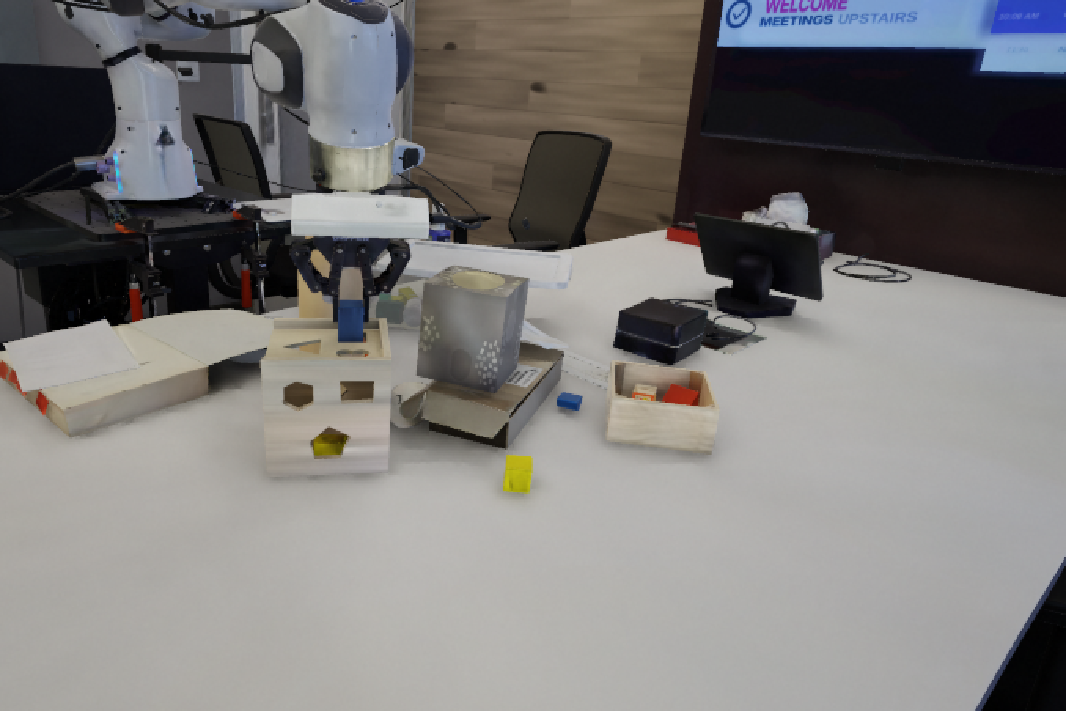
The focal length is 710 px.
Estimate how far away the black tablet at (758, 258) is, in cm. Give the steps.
Actual size ≈ 19.3 cm
Opposite edges: (756, 223), (763, 317)
Size in the image = √((763 − 756)² + (317 − 223)²) = 94 px
Distance = focal length × actual size / size in the image = 710 × 19.3 / 94 = 145.8 cm
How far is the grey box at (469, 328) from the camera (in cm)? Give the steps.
Actual size ≈ 16.2 cm
Opposite edges: (462, 385), (478, 269)
Size in the image = √((478 − 462)² + (385 − 269)²) = 117 px
Distance = focal length × actual size / size in the image = 710 × 16.2 / 117 = 98.3 cm
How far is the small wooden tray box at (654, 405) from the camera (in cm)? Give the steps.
Actual size ≈ 14.5 cm
Opposite edges: (605, 399), (719, 414)
Size in the image = √((719 − 605)² + (414 − 399)²) = 115 px
Distance = focal length × actual size / size in the image = 710 × 14.5 / 115 = 89.5 cm
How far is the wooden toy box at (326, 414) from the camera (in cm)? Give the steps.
Actual size ≈ 19.4 cm
Opposite edges: (326, 317), (326, 474)
Size in the image = 474 − 317 = 157 px
Distance = focal length × actual size / size in the image = 710 × 19.4 / 157 = 87.7 cm
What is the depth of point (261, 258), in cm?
130.8
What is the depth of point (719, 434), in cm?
94.5
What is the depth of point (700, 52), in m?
2.279
